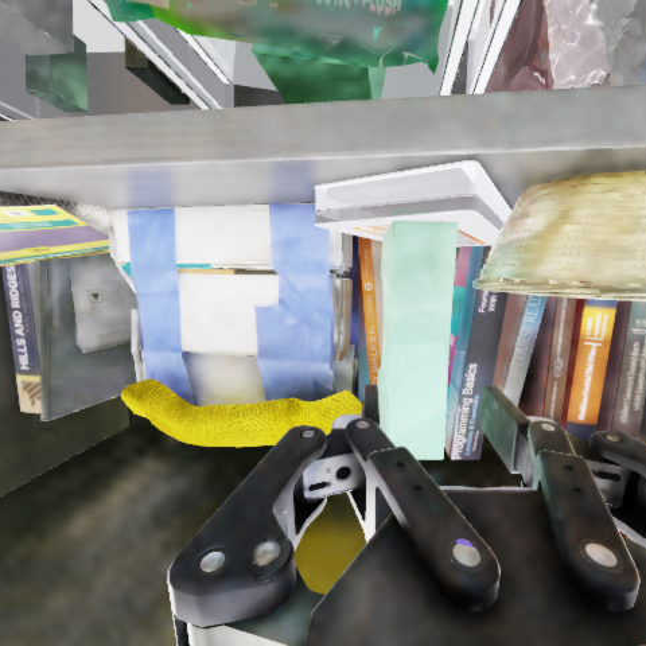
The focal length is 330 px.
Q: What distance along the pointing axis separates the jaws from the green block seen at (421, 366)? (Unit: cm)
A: 3.5 cm along the approach axis.
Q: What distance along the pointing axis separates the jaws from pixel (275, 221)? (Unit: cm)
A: 11.2 cm along the approach axis.
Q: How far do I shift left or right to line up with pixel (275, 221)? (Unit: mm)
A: 100 mm to the left, approximately.
